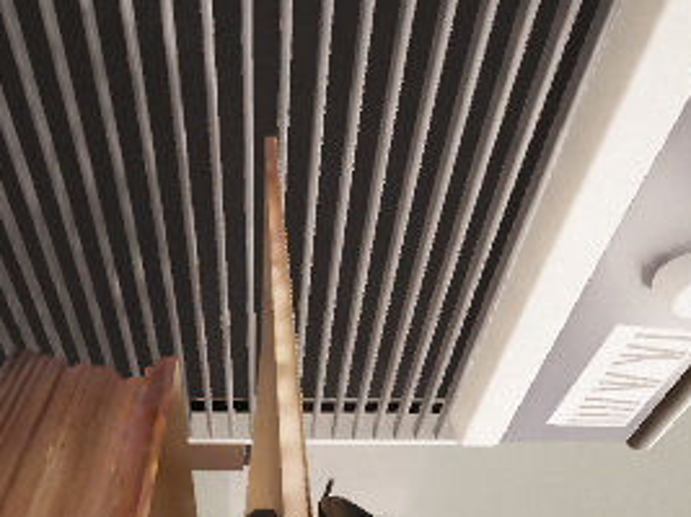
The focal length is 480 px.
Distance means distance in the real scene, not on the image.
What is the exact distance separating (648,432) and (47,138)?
413 millimetres

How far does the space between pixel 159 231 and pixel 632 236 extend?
22.7 cm

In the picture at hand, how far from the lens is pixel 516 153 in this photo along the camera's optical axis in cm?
21.9

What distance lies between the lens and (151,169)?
19.4 cm

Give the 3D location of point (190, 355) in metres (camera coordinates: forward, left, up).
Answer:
(0.329, 0.111, -0.065)

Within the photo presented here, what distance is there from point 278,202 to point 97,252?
6.77 inches

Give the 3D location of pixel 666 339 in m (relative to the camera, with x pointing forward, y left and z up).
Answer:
(0.323, -0.174, -0.041)

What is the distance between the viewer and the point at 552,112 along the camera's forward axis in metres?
0.243

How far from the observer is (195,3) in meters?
0.178

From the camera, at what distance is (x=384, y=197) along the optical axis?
0.262m

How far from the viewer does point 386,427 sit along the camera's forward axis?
376mm

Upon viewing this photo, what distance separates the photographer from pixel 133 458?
190 millimetres

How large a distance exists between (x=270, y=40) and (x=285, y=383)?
15.8 cm

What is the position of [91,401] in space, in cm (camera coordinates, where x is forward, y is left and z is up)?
(20.5, 11.4, -6.3)

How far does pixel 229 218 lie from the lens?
25.5 cm

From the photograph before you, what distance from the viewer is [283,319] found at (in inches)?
4.02
